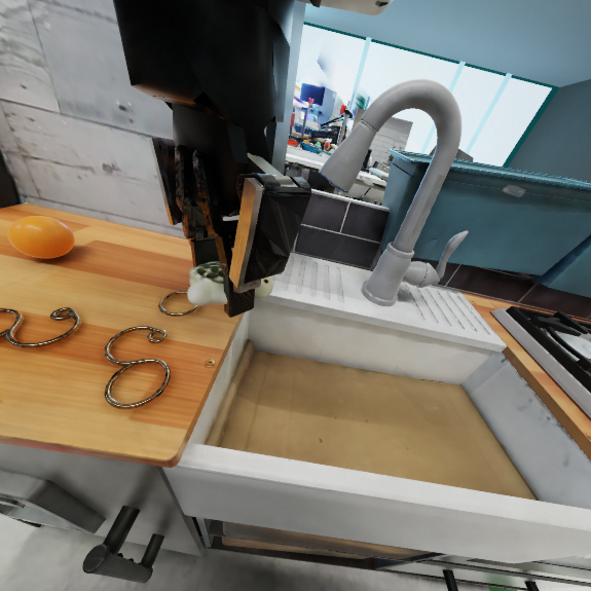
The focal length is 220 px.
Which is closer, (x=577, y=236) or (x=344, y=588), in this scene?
(x=577, y=236)

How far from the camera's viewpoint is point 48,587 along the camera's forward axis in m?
0.443

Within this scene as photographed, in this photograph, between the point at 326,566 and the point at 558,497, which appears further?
the point at 326,566

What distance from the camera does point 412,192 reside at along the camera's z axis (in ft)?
0.790

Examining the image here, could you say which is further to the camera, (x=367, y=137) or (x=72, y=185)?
(x=72, y=185)

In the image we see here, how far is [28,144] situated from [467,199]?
0.526 m

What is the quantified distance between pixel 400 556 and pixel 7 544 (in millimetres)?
713

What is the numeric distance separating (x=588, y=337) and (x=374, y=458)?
35.9 cm

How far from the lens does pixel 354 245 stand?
332 mm

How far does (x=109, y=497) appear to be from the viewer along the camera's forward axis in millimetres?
217

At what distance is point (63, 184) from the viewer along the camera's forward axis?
0.298 meters

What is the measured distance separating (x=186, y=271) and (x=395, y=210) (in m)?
0.268

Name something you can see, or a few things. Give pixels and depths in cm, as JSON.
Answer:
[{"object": "white turtle", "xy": [210, 287], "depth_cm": 15.5}, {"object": "orange", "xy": [29, 239], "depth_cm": 21.3}, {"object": "metal hook", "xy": [10, 332], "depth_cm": 16.8}, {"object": "grey faucet spout", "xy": [389, 101], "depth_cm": 17.4}]

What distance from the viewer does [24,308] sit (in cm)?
18.9

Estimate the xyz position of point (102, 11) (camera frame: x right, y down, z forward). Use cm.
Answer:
(-17.5, -26.1, 19.7)

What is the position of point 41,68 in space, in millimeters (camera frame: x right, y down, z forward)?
(-258, -234, 228)

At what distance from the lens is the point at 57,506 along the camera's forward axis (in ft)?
0.719

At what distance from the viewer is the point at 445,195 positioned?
0.238 m
